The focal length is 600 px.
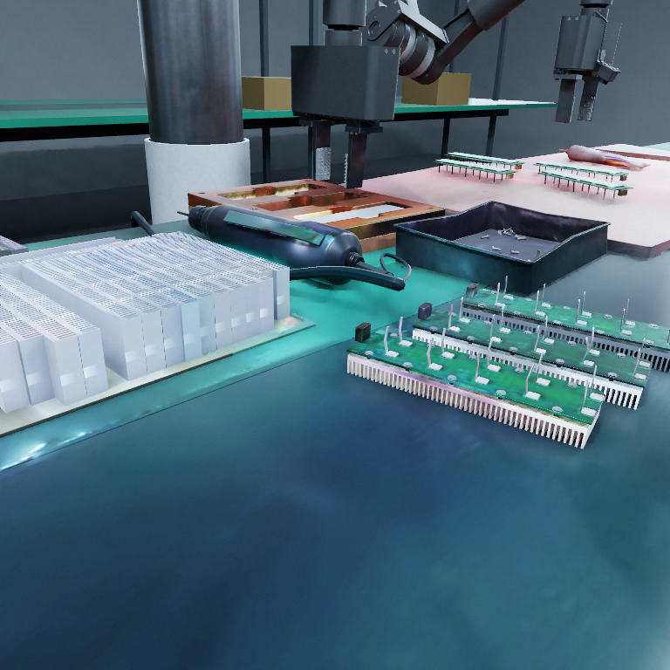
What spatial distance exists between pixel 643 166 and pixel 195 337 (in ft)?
3.85

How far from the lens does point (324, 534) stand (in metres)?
0.28

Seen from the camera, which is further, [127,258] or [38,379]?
[127,258]

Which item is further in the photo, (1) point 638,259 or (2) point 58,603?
(1) point 638,259

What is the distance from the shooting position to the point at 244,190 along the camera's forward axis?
2.843 ft

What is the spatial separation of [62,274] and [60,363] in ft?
0.44

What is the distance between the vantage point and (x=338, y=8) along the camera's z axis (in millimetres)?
636

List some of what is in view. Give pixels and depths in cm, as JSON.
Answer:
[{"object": "black screwdriver cable", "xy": [367, 275], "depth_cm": 50.0}, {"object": "stacked heatsink", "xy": [129, 289], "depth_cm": 44.1}, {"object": "green circuit board", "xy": [532, 398], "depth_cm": 36.4}, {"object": "dark screw tray", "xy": [462, 251], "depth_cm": 62.5}, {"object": "beige cardboard sheet", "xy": [10, 419], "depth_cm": 35.7}]

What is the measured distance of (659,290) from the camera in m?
0.62

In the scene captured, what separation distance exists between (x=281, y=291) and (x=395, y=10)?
26.15 inches

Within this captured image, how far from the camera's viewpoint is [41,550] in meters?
0.27

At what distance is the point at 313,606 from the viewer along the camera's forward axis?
242 mm

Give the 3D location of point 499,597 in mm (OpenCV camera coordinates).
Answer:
(69, 109, 249)

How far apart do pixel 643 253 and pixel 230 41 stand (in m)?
0.69

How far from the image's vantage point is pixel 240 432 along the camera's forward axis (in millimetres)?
357

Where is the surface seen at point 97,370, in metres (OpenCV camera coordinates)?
(-0.152, 0.023, 0.381)

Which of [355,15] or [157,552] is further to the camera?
[355,15]

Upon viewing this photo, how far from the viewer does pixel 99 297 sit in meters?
0.43
